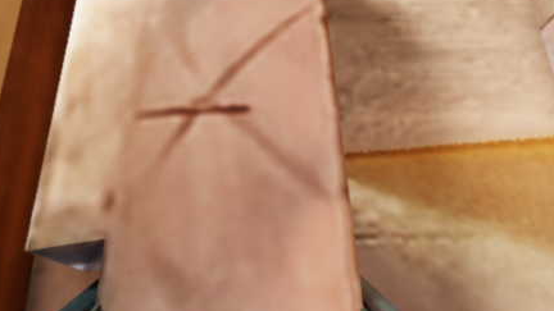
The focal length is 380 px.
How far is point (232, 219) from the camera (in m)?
0.08
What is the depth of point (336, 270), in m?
0.08
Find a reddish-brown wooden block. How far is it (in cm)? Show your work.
Position in the image: (203, 115)
Endpoints: (37, 189), (343, 151)
Span in the image = √((343 − 37)² + (189 − 151)²) = 308 px
Actual span ≈ 7.0 cm
Depth = focal length × actual span / span in the image = 380 × 7.0 / 308 = 8.6 cm
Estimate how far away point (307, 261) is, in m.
0.08
